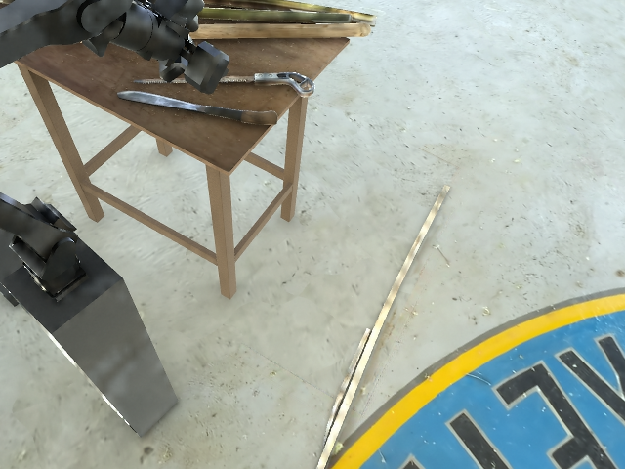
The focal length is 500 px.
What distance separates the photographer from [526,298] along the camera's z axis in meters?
1.851

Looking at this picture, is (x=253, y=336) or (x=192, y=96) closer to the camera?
(x=192, y=96)

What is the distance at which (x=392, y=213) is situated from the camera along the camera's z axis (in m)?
2.010

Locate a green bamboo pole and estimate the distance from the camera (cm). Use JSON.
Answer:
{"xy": [332, 16], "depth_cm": 131.0}

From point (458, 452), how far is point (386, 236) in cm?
79.4

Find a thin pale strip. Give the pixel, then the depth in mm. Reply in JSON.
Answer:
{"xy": [351, 388], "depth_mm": 1592}

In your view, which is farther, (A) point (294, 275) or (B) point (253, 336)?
(A) point (294, 275)

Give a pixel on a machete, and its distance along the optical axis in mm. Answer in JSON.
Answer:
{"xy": [154, 101], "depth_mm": 1113}

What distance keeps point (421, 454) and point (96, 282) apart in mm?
1108

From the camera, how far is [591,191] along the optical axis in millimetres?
2193

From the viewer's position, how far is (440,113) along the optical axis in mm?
2374

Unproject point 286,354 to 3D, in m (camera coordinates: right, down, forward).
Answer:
(-0.084, 0.390, 1.642)

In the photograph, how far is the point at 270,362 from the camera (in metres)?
1.620

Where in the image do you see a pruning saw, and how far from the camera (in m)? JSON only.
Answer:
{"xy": [291, 76], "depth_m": 1.198}

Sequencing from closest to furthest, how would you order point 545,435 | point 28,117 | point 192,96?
point 192,96 < point 545,435 < point 28,117

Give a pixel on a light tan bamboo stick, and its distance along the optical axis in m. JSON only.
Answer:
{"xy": [214, 30], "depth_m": 1.231}

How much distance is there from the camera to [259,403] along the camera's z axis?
1.547 meters

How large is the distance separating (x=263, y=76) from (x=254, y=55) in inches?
4.06

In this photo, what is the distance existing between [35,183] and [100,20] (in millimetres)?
1561

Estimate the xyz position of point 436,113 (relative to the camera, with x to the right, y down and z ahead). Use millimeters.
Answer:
(585, -570, 2371)

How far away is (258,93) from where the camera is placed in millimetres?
1169

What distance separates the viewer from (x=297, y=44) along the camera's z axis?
50.50 inches
